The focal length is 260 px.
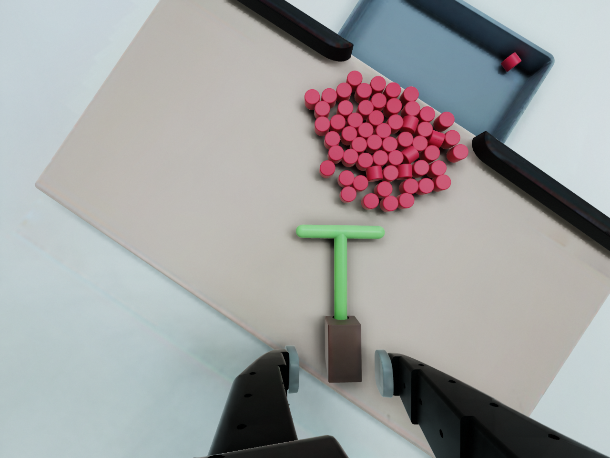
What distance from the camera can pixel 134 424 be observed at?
0.121m

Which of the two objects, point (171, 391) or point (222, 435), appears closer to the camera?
point (222, 435)

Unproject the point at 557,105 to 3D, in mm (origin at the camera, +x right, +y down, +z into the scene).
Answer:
(117, -57, 122)

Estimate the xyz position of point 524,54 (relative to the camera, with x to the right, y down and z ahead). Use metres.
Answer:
(0.095, -0.075, 0.114)

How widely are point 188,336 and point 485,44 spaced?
0.189 m

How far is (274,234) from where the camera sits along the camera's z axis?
10.5 cm

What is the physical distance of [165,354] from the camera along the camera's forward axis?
12.1 cm

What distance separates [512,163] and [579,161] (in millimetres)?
56

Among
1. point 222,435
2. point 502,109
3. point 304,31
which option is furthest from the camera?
point 502,109

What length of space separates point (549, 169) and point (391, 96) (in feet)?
0.282

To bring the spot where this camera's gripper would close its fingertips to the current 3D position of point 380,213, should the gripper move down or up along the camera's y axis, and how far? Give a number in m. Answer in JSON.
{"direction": "up", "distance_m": 0.050}

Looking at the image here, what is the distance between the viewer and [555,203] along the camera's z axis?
0.099 meters

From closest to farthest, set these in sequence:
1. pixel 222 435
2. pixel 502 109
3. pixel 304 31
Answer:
1. pixel 222 435
2. pixel 304 31
3. pixel 502 109

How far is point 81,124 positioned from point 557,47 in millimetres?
212

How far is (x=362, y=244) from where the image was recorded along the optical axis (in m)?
0.104

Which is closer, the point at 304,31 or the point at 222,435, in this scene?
the point at 222,435

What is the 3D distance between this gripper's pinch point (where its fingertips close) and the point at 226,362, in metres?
0.058

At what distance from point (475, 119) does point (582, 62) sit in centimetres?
5.8

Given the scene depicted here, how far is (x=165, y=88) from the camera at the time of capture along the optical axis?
10.6 centimetres

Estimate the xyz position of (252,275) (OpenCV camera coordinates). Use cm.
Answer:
(-2.1, 1.8, 10.5)

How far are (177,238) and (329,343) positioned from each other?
7.0 cm

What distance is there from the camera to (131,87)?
0.106 m

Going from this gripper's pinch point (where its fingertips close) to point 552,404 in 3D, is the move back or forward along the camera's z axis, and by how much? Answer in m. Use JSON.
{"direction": "forward", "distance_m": 0.030}

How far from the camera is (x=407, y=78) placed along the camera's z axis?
120 mm

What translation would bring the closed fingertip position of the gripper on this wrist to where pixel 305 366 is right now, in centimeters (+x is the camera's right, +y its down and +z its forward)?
(-0.9, 1.0, 1.4)

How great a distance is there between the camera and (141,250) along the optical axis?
0.105m
